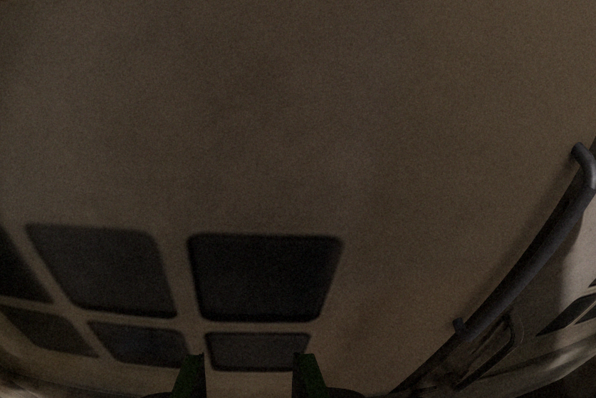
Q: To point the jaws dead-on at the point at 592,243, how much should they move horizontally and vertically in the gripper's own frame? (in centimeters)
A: Right by 30.7 centimeters; up by 3.0 centimeters.
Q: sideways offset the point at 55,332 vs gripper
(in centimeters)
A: Left by 18.6 centimeters.
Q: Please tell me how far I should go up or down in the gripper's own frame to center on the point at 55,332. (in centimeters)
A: Down by 5.8 centimeters.
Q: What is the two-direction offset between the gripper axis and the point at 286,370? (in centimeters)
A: Right by 4.0 centimeters; down by 10.2 centimeters.
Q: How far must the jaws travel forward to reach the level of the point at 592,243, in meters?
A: 0.073 meters.
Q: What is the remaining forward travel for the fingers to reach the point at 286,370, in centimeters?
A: 20.2 centimeters.
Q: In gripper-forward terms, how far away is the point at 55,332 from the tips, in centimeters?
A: 16.1 centimeters.
